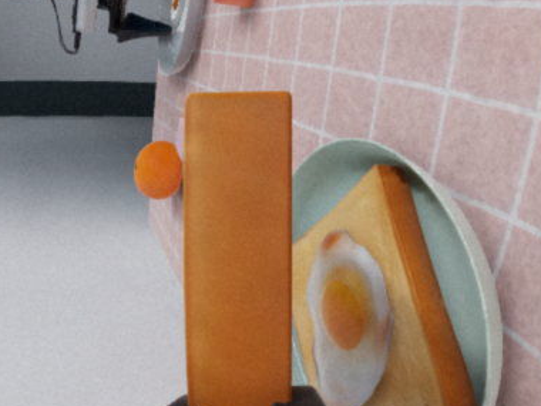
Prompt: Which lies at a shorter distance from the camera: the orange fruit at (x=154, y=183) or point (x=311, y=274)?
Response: point (x=311, y=274)

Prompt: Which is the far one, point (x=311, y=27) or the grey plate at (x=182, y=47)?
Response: the grey plate at (x=182, y=47)

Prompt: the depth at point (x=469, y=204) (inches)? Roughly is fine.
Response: ~7 inches

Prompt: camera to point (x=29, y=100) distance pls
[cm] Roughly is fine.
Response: ~170 centimetres

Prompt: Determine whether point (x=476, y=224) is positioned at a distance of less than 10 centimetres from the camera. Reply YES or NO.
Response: NO

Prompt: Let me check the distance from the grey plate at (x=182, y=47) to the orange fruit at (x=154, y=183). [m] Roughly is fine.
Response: ~0.16 metres

